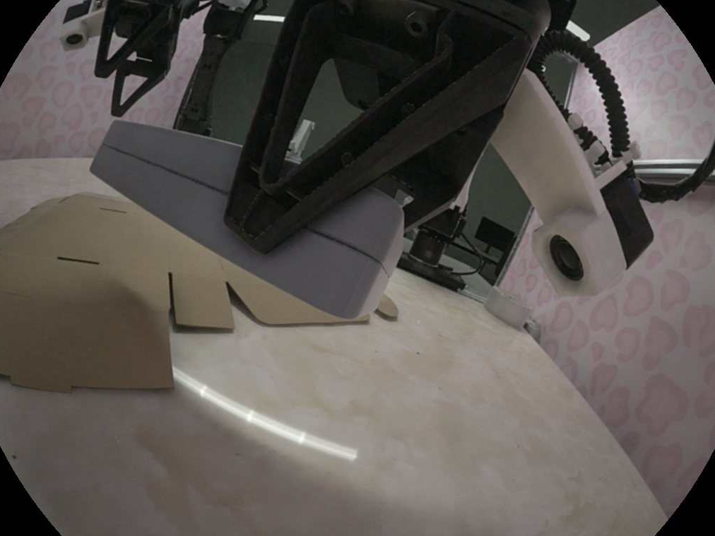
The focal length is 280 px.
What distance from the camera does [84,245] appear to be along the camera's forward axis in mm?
141

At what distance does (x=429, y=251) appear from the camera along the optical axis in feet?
1.707

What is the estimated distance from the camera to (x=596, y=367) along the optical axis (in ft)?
1.063

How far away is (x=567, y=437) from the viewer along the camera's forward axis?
0.550 ft

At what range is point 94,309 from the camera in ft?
0.326

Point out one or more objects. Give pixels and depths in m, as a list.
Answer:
- flat gray block [361,246]: 0.062 m

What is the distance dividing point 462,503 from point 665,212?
1.751 feet

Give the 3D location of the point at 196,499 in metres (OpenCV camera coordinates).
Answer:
(-0.059, 0.085, 0.063)

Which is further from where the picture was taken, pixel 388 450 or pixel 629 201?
pixel 388 450

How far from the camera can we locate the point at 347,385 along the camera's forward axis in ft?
0.550

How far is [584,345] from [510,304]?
0.176 meters

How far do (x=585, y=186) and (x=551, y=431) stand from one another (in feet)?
0.737

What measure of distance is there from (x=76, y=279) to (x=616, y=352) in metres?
0.637

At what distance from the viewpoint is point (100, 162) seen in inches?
3.37

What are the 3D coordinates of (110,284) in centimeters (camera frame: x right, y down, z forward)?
(-15.3, 1.0, 12.3)

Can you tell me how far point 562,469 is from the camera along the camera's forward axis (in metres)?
0.128

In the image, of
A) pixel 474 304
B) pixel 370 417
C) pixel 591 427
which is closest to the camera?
pixel 370 417

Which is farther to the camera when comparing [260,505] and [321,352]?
[321,352]
